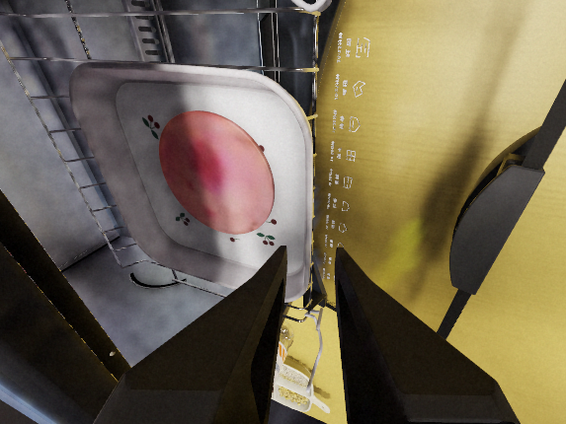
the pink oval disc at column 211, row 149 broader than 5.6 cm
Answer yes or no.
Yes.
Which is the closer of the two, the white divided plate at column 290, row 387 or the white square dish at column 132, row 123?
Checking the white divided plate at column 290, row 387 against the white square dish at column 132, row 123, the one with less depth is the white square dish.
How far is the pink oval disc at column 211, row 149 from where the picture was taken? Give it in centimeters.
The range from the camera to the pink oval disc at column 211, row 149 is 14.3 cm.
